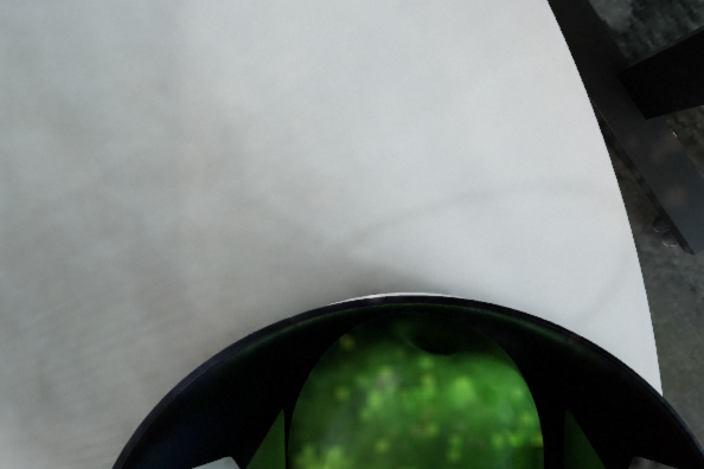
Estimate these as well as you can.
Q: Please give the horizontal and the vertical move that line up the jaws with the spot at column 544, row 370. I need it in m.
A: right by 0.044 meters / up by 0.012 meters
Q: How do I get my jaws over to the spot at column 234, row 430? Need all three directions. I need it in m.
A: left by 0.066 meters / down by 0.011 meters / forward by 0.013 meters
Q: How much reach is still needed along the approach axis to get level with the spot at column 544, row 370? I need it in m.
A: 0.013 meters
